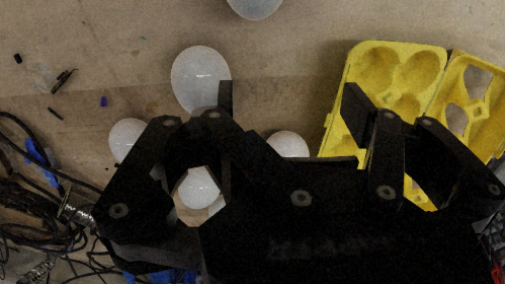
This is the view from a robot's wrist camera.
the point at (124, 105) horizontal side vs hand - left
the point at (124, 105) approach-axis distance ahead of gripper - 3 in
